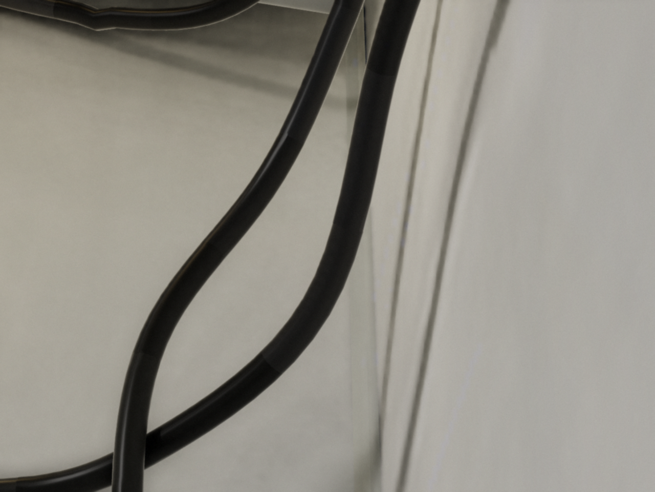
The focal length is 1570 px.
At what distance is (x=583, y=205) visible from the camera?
0.247m

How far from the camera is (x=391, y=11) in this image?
13.02 inches

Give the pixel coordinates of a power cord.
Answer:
(324, 61)

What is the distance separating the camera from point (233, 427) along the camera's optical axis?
1.352ft

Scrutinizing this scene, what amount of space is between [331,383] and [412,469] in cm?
7.3

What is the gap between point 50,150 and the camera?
483 mm

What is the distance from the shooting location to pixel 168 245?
460 mm

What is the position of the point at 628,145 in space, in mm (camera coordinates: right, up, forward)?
(44, 15, 228)

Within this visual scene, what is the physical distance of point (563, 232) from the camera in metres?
0.257

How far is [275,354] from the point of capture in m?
0.353

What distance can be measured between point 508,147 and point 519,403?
0.057 meters

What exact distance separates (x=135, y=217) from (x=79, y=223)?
0.017 meters

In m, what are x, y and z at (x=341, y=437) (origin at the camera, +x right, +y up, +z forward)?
(0.004, -0.051, 0.416)

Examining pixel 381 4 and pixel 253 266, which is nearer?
pixel 253 266

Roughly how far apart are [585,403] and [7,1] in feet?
1.134

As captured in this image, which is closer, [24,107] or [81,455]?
[81,455]

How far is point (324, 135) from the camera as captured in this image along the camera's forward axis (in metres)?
0.513

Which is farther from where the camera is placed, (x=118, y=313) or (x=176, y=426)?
(x=118, y=313)

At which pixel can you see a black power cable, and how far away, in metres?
[383, 74], 0.337 metres
